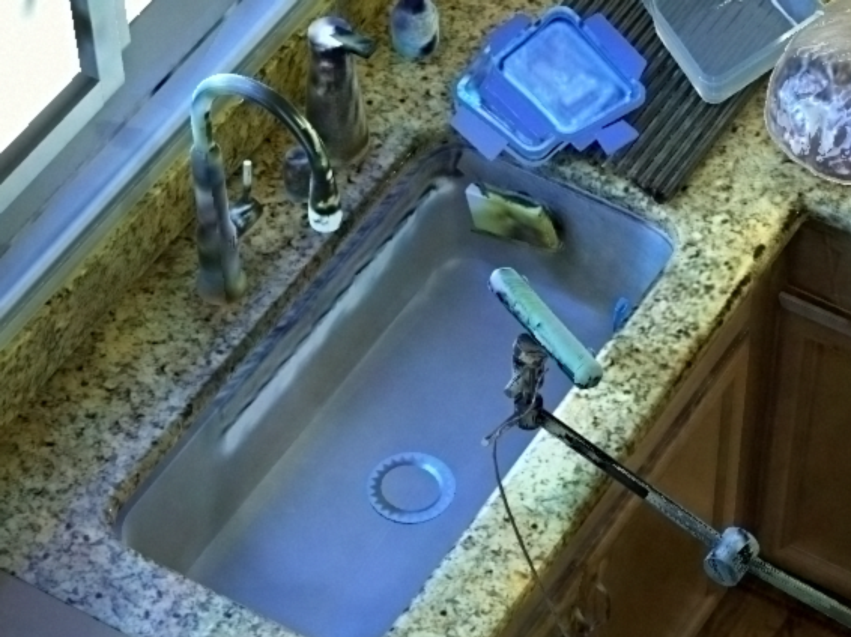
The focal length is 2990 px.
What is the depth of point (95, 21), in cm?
341.3
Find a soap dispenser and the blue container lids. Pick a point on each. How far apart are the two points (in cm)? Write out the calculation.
Soap dispenser: at (333, 36), depth: about 362.0 cm
Blue container lids: at (567, 69), depth: about 380.4 cm
Offset across the image: about 29.0 cm
Depth offset = 380.4 - 362.0 = 18.4 cm
Distance = sqrt(offset across the image^2 + depth offset^2) = sqrt(29.0^2 + 18.4^2) = 34.3 cm
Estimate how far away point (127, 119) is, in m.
3.50
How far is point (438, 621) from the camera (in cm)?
333.6
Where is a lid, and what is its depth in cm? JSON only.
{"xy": [472, 131], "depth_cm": 377.1}
